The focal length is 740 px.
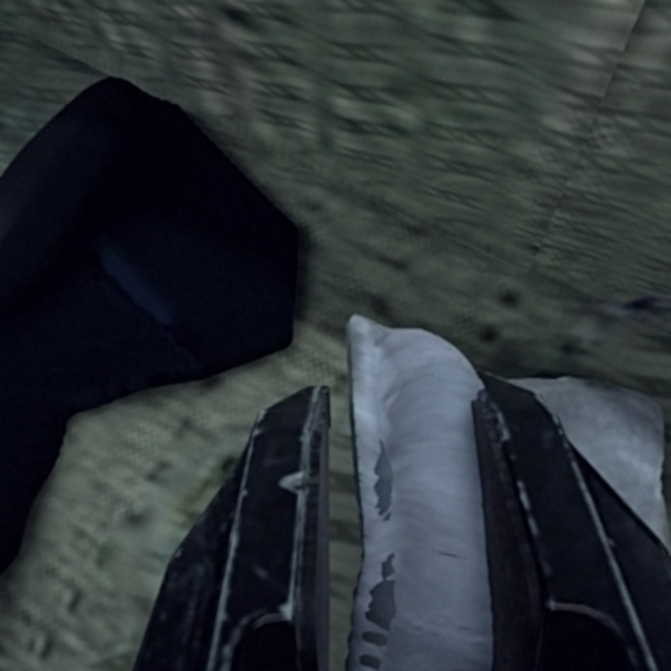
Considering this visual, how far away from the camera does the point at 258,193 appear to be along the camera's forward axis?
0.173 m

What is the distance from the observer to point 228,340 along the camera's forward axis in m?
0.161

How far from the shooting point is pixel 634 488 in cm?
13.7

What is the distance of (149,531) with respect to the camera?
0.158 meters

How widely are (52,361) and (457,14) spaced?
106 mm

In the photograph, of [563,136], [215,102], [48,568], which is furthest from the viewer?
[215,102]

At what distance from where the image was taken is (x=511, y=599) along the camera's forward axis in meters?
0.067

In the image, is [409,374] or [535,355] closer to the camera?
[409,374]

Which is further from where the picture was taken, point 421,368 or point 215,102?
point 215,102

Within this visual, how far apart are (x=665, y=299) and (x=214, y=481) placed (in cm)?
10.4

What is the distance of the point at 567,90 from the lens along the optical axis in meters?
0.117

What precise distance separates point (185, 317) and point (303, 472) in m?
0.093

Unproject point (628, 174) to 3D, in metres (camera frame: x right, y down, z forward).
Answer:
(0.050, -0.028, 0.126)

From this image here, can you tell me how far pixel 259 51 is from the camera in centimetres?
15.5

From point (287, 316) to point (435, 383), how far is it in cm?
7.7

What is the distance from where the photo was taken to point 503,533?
70mm

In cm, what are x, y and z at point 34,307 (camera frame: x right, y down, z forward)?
(-6.5, -0.6, 15.9)
